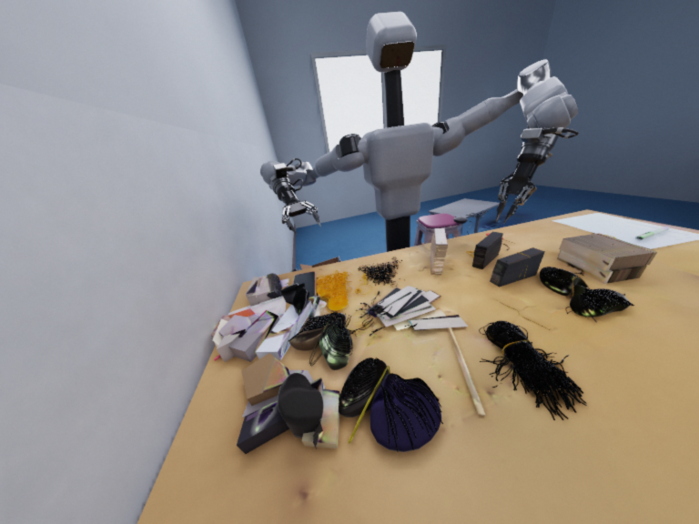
Of the two, pixel 609,447 and pixel 205,372, which one is farther back?
Pixel 205,372 is further.
Of the two, pixel 470,260 and pixel 236,184, which one is farther back?
Pixel 236,184 is further.
Of the two, pixel 148,468 and pixel 20,521, which one is farther back?
Pixel 148,468 is further.
